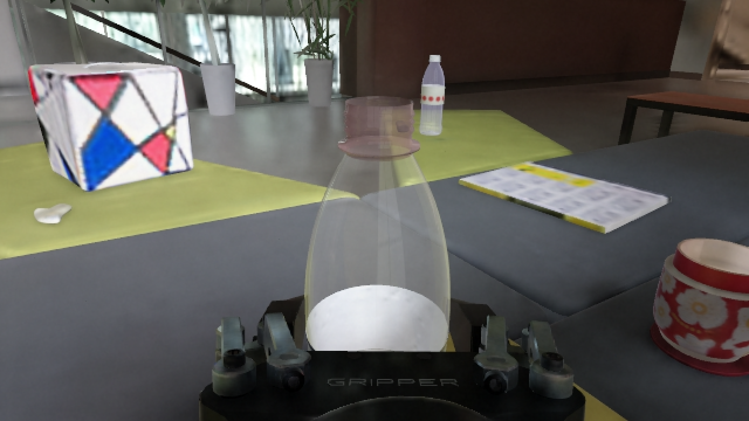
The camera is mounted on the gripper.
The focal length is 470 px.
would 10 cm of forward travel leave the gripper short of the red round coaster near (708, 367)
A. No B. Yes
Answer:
B
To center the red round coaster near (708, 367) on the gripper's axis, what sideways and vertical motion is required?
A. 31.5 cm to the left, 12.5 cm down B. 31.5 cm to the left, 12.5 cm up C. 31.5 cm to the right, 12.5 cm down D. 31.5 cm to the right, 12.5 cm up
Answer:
C
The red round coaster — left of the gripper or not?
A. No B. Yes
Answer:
A
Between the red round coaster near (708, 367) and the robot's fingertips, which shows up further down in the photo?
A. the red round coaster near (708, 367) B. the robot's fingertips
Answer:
A
